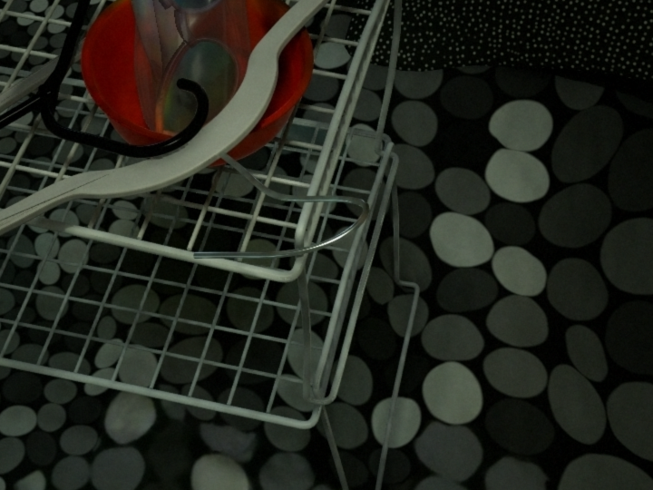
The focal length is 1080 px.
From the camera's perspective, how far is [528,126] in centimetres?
101.2

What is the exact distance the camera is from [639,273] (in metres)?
0.95

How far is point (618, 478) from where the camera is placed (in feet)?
2.79

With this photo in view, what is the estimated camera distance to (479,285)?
94.3 centimetres

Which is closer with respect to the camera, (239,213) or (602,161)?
(239,213)

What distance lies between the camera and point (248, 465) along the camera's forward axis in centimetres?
84.0

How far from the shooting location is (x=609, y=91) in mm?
1011

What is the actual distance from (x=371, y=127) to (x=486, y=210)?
0.458 feet

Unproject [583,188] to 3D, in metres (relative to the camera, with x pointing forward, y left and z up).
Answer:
(0.983, -0.233, 0.051)

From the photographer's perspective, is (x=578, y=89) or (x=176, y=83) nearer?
(x=176, y=83)

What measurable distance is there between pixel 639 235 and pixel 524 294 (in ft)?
0.39

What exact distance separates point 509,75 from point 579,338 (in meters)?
0.26

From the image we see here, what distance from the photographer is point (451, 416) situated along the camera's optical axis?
87.7cm

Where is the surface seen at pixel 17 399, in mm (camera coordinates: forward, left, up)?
(876, 250, -125)

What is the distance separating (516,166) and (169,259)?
32.9 centimetres

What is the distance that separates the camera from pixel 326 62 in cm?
106.5

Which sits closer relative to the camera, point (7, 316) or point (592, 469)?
point (592, 469)
